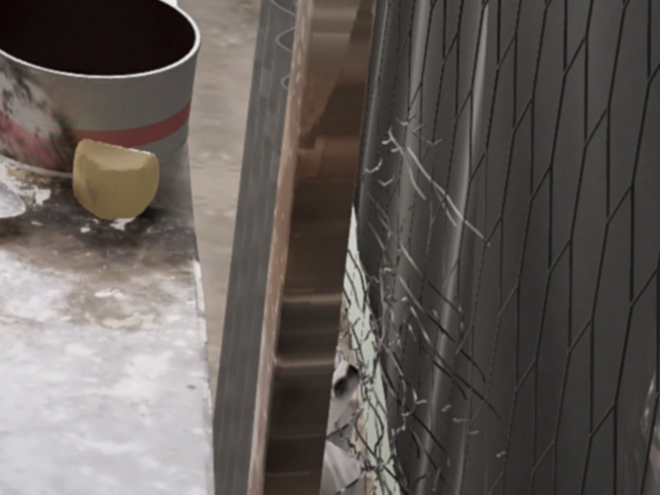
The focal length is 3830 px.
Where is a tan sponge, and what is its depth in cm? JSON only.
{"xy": [115, 179], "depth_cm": 273.9}
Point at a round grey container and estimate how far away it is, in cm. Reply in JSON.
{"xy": [23, 101], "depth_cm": 280.4}
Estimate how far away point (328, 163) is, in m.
2.160
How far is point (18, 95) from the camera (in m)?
2.805
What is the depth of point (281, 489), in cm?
224.8
